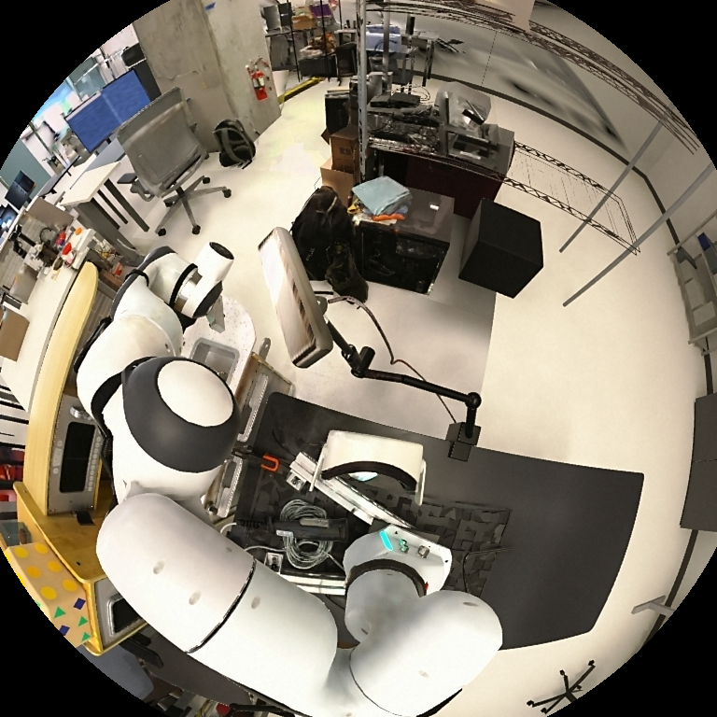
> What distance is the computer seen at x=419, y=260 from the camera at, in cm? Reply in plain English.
The distance from the camera to the computer seen at x=419, y=260 comes out to 129.9 centimetres.
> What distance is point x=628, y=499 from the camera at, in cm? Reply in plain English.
The distance from the camera to point x=628, y=499 comes out to 50.5 centimetres.
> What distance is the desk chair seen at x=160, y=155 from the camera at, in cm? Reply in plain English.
The distance from the camera to the desk chair seen at x=160, y=155 comes out to 104.6 centimetres.
